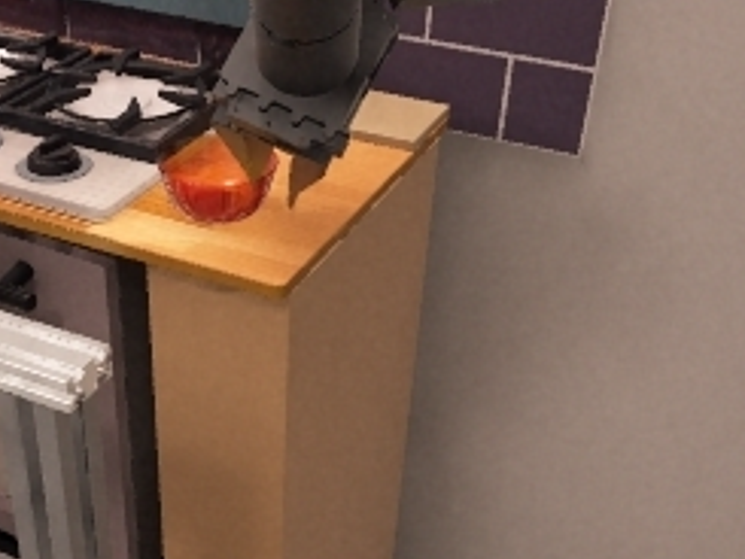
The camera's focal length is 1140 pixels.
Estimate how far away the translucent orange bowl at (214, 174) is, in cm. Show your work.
Actual size: about 7.5 cm
Edge pixels: (155, 161), (267, 196)
Apparent size = sqrt((267 - 155)^2 + (196 - 161)^2) = 117 px
Distance from the camera = focal length * actual size / apparent size = 1140 * 7.5 / 117 = 73.1 cm
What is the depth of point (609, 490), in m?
0.986
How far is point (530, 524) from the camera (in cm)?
104.7
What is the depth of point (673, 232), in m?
0.836
